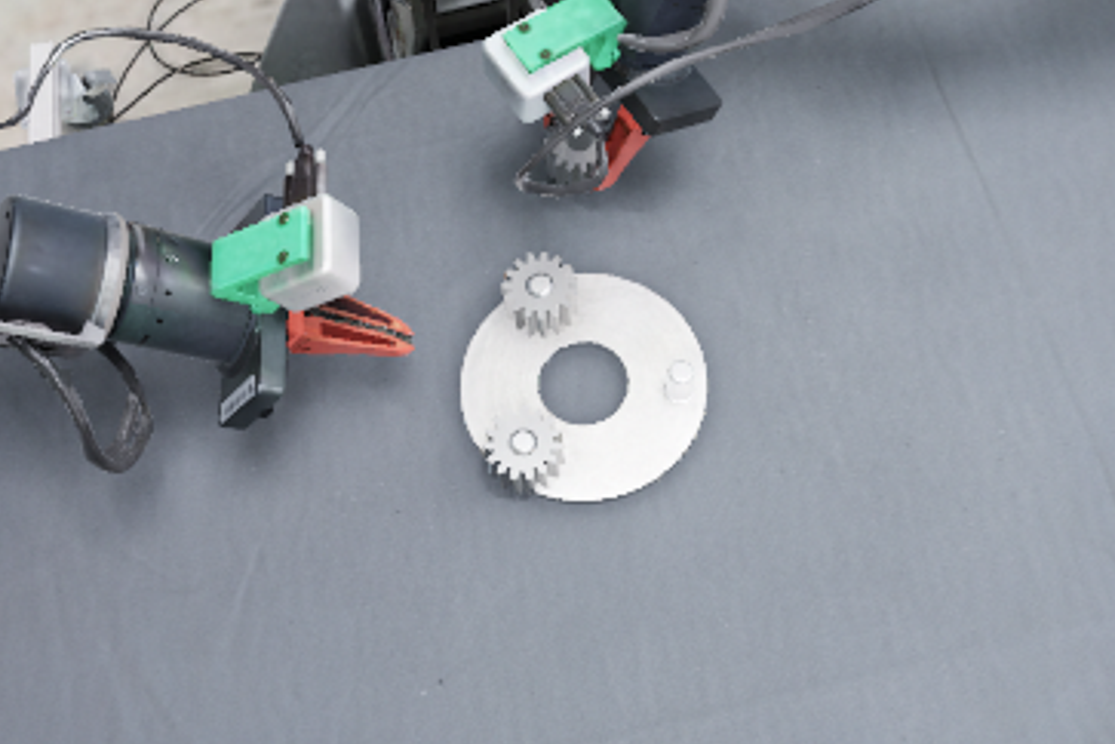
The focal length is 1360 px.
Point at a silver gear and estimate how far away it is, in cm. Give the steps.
Pixel: (496, 456)
Endpoints: (517, 415), (533, 494)
Size in the image = sqrt((533 - 517)^2 + (494 - 415)^2) = 81 px
Actual size: about 4.3 cm
Depth = focal length * actual size / size in the image = 1360 * 4.3 / 81 = 72.2 cm
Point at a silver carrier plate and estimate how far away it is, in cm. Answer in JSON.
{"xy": [615, 450], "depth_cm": 74.0}
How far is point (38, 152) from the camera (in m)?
0.843
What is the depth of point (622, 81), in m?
0.703
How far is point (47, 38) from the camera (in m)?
1.990
